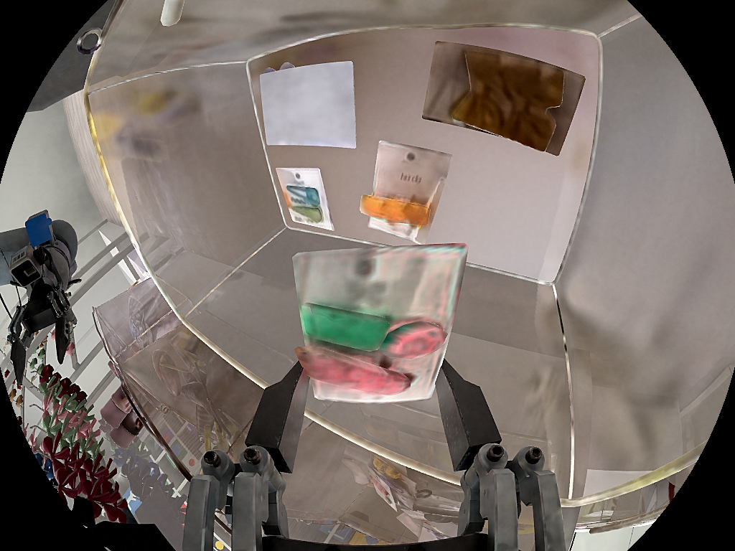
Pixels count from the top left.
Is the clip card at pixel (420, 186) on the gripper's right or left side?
Right for the clip card at pixel (420, 186).
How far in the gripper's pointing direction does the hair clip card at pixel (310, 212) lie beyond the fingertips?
Still 175 mm.
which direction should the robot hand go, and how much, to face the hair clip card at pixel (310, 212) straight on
The move is 63 mm to the left and 40 mm up.
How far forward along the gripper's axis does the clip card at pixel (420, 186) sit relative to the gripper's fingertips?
I'd say 112 mm.
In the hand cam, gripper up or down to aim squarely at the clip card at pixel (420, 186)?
Needs to go up.
